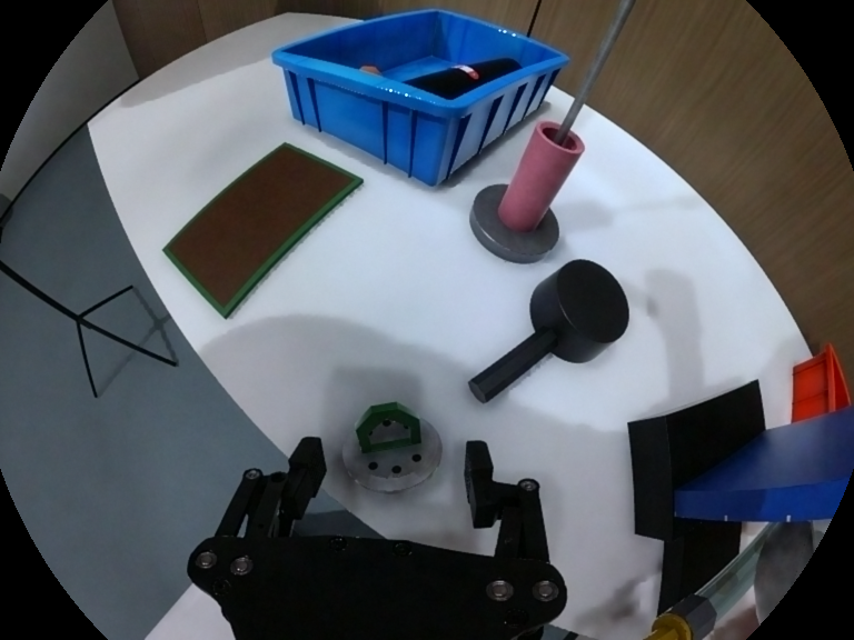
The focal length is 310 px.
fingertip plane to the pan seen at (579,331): 0.042 metres
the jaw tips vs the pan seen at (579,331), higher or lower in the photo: lower
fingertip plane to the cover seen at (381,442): 0.013 metres
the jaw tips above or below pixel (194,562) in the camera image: above
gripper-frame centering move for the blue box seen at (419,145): 0.009 metres right; 0.153 metres up
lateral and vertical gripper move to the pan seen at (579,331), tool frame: 0.092 metres right; 0.044 metres up
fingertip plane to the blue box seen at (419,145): 0.096 metres
